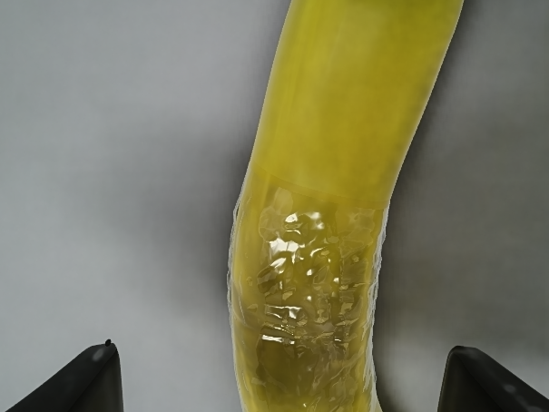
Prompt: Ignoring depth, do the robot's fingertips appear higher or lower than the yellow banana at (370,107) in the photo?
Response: In the photo, the robot's fingertips appear lower than the yellow banana at (370,107).

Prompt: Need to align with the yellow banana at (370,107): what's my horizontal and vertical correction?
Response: 17 mm to the right and 54 mm up to line up with the yellow banana.

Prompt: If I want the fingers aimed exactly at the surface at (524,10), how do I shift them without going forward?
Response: Correction is 53 mm to the right and 71 mm up.

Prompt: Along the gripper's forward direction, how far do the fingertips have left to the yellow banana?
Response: 10 mm from the fingertips.

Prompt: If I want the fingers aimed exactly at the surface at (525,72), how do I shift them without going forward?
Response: Go 55 mm to the right and 58 mm up.

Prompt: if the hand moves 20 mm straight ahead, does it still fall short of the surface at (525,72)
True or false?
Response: true

